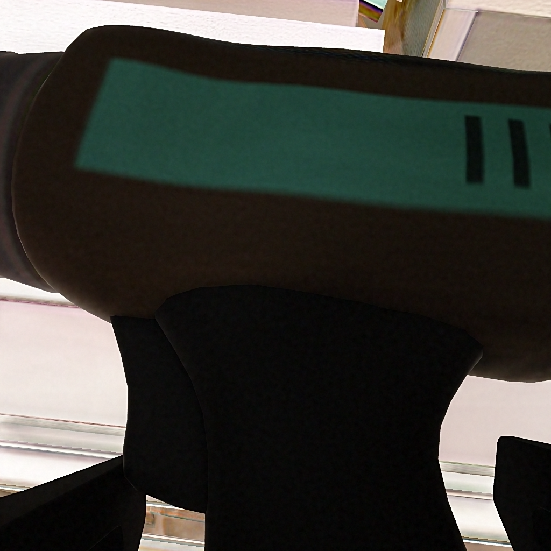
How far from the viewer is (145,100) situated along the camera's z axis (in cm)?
8.3

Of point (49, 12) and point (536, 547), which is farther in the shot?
point (49, 12)

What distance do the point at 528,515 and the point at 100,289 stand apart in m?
0.083

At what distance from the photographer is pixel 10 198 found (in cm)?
8.6

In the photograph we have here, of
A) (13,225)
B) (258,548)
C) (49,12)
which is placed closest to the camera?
(258,548)

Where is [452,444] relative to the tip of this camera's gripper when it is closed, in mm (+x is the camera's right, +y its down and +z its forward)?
(49, 15, 62)

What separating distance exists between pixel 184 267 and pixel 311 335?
0.022 m

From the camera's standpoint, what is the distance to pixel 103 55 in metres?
0.086

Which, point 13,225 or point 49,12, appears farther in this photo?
point 49,12

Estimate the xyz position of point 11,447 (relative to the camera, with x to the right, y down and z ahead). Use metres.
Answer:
(-0.098, 0.064, 0.184)

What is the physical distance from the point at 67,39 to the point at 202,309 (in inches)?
14.61

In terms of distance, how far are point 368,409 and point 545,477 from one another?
3.3 cm

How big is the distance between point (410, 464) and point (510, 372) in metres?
0.033

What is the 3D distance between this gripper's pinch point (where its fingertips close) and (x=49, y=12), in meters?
0.410

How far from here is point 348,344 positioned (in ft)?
0.246

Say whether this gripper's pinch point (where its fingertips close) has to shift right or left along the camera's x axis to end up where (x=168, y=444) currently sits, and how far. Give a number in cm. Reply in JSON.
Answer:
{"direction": "left", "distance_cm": 2.6}

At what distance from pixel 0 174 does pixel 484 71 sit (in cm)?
8.5

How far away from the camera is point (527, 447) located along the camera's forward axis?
0.282ft

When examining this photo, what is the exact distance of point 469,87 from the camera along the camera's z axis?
81 mm

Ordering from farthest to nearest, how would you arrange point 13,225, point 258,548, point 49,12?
1. point 49,12
2. point 13,225
3. point 258,548

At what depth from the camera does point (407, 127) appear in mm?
76

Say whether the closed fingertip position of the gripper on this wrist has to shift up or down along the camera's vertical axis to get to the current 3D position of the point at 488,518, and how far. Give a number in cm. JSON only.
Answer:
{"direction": "down", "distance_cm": 4.6}

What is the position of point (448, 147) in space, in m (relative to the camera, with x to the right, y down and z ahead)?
(0.025, -0.019, 0.073)

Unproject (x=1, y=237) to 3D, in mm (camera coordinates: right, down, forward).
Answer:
(-50, -7, 90)

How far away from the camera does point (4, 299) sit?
18.3 cm

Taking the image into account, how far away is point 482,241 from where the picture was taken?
6.9 centimetres
